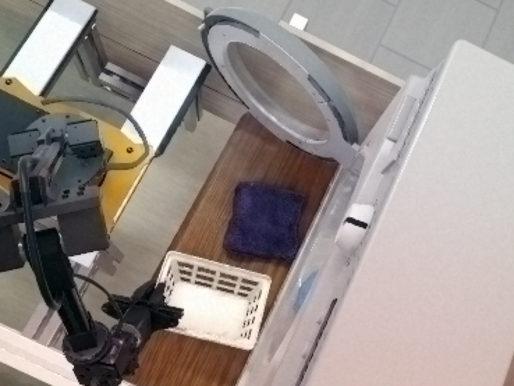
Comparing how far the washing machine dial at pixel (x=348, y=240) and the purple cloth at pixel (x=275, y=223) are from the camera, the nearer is the washing machine dial.
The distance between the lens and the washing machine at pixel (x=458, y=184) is 56.6 cm.
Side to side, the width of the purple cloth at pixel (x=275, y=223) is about 10.0 cm.
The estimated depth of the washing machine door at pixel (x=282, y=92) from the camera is 83.8 cm.
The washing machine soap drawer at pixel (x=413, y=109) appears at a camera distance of 62.4 cm.
